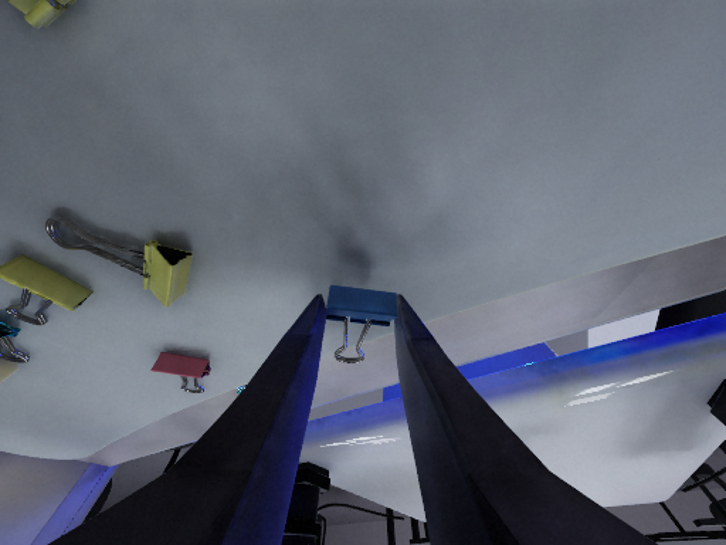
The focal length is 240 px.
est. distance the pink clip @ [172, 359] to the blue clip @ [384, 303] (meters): 0.14
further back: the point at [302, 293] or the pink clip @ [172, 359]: pink clip @ [172, 359]
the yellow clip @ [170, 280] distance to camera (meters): 0.09
